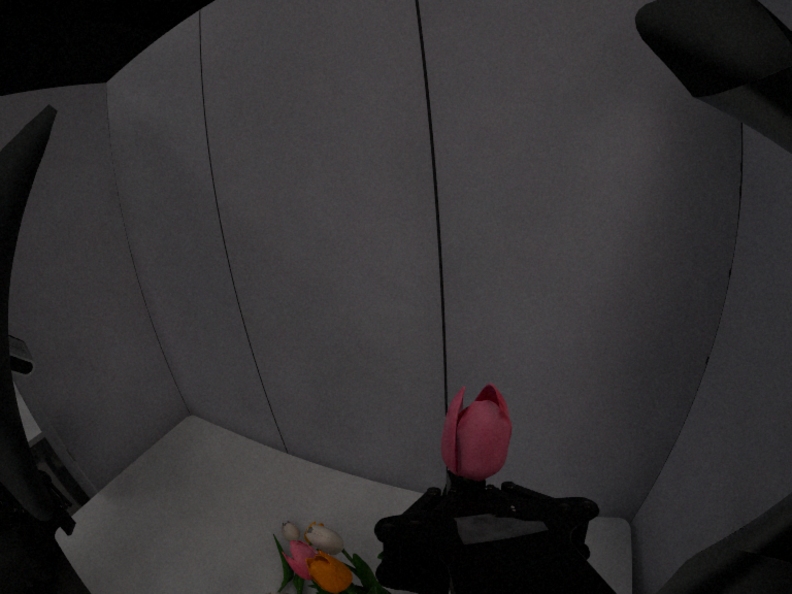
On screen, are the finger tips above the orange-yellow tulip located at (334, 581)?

Yes.

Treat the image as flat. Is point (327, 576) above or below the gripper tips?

Point (327, 576) appears below the gripper tips in the image.

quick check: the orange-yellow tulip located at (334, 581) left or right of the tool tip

Confirmed: left.

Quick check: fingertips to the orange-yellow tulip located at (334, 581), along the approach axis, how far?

About 8.7 centimeters along the axis.

